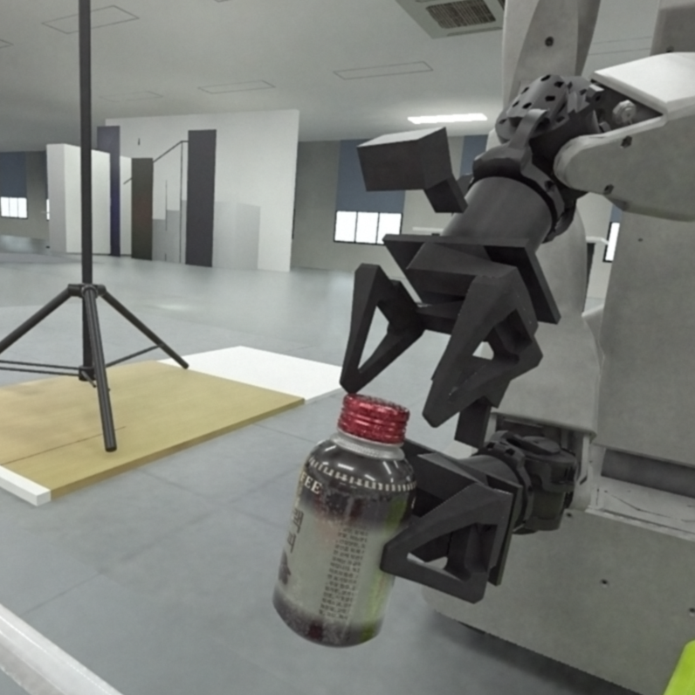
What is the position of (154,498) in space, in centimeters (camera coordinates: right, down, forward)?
(-37.1, 29.0, 100.8)

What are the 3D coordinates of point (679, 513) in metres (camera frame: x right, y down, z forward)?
(0.360, 0.181, 0.593)

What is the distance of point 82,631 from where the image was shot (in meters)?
0.65

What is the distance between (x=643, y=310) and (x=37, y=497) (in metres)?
1.00

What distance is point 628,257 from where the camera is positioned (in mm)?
630

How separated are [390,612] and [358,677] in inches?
5.22

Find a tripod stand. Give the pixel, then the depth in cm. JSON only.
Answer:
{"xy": [95, 358], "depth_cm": 123.9}

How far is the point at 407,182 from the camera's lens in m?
0.27

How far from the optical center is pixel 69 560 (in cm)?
79.1

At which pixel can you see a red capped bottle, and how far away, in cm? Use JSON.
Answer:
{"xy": [320, 574], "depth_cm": 27.2}

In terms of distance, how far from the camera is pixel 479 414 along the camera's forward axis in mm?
366

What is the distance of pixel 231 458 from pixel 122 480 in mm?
247

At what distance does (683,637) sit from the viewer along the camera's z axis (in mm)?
553

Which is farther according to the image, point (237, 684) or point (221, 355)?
point (221, 355)

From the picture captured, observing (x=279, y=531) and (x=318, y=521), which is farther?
(x=279, y=531)

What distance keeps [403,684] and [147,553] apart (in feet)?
1.45

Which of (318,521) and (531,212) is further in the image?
(531,212)

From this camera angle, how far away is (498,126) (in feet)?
1.22

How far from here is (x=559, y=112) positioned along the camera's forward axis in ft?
1.13
